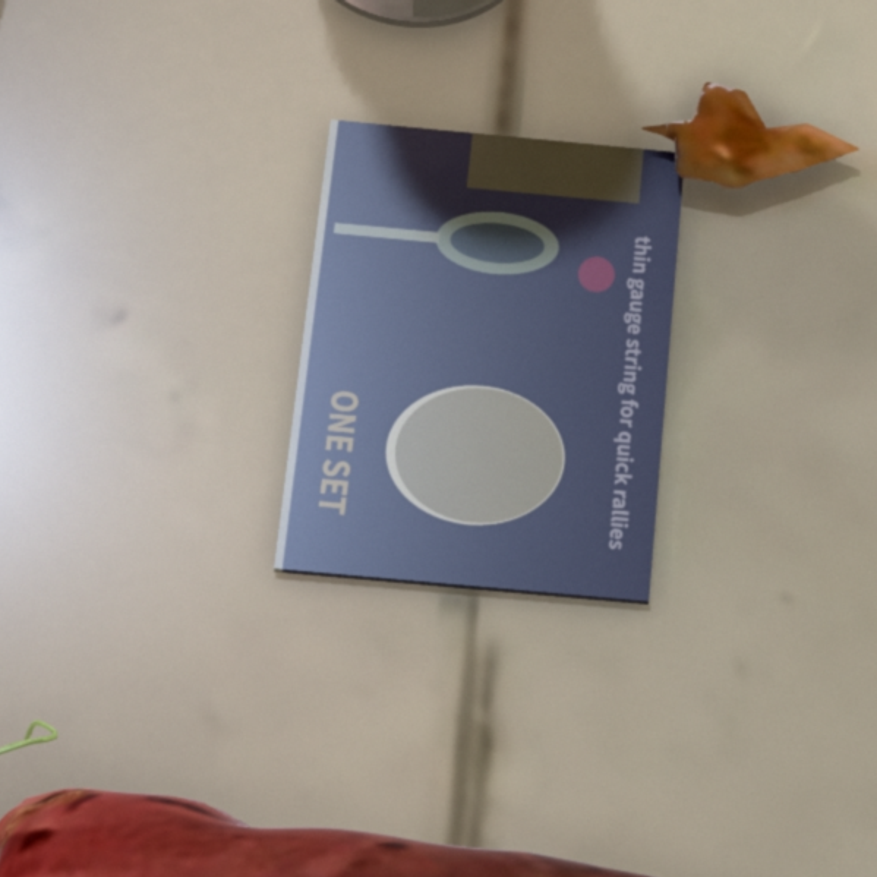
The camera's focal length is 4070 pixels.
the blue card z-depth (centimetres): 103.9
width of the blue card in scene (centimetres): 9.4
